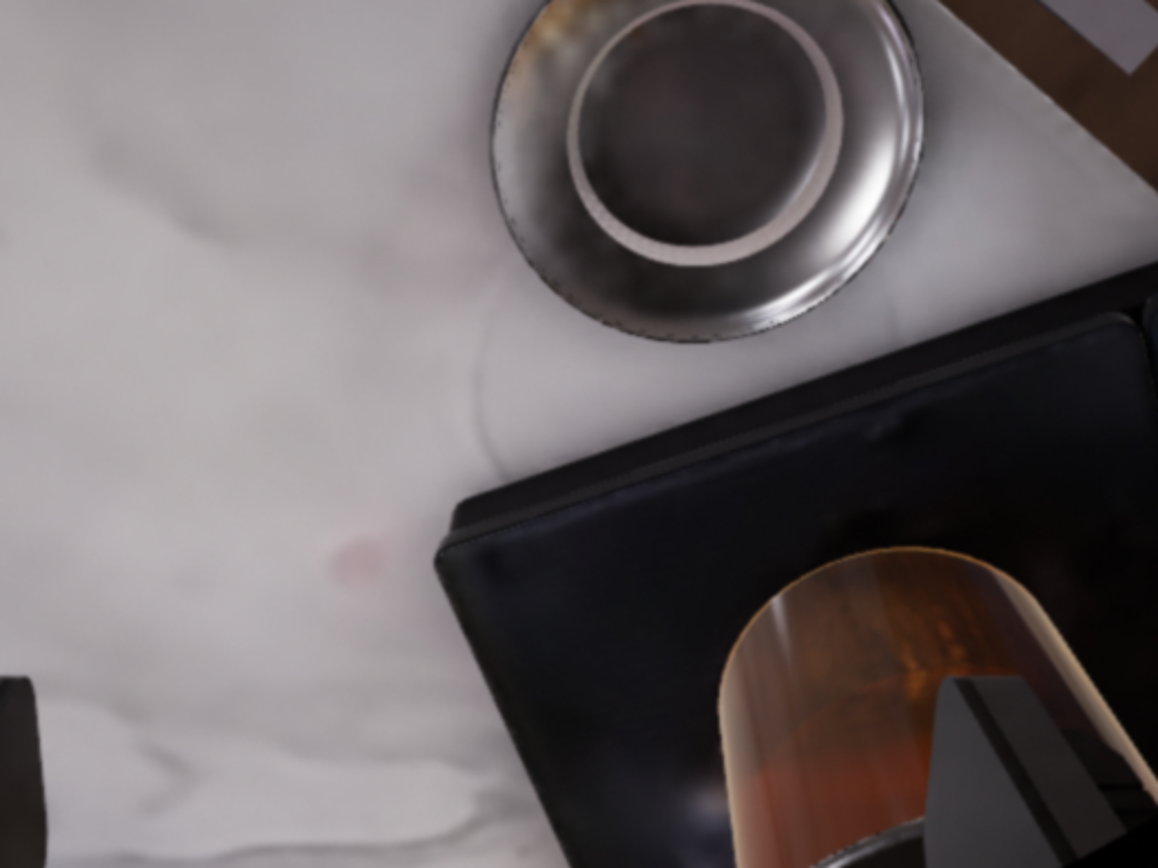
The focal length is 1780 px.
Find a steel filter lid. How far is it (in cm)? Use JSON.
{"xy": [685, 182], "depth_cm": 30.7}
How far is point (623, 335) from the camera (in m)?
0.32
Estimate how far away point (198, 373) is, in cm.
32.6
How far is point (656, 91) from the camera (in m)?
0.30
